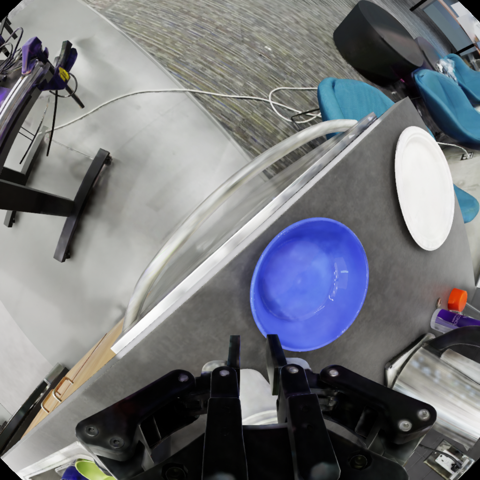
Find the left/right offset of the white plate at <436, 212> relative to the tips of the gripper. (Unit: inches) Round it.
15 inches right
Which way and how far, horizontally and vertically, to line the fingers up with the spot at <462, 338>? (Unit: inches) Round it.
14 inches right / 4 inches down
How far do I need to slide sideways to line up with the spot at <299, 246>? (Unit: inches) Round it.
2 inches right
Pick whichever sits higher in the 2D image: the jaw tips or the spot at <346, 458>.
The jaw tips
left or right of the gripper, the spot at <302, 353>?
Right
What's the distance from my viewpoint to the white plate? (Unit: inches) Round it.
Around 12 inches
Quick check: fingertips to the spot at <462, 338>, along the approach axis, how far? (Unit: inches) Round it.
Around 3 inches
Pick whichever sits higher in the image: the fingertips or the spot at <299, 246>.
The spot at <299, 246>
